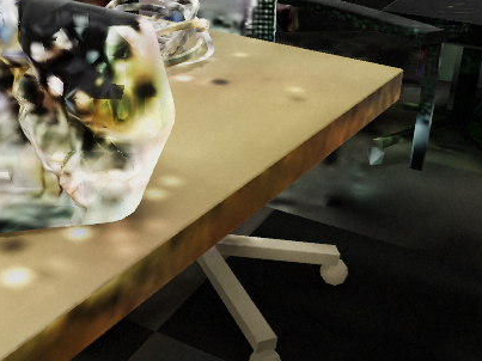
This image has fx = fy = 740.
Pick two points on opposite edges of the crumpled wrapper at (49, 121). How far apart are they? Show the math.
True size: about 11.3 cm
Endpoints: (27, 229), (75, 1)
Size in pixels = sqrt((75 - 27)^2 + (229 - 1)^2) = 233 px
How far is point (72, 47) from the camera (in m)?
0.335
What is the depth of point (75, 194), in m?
0.352
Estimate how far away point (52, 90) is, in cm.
33.8
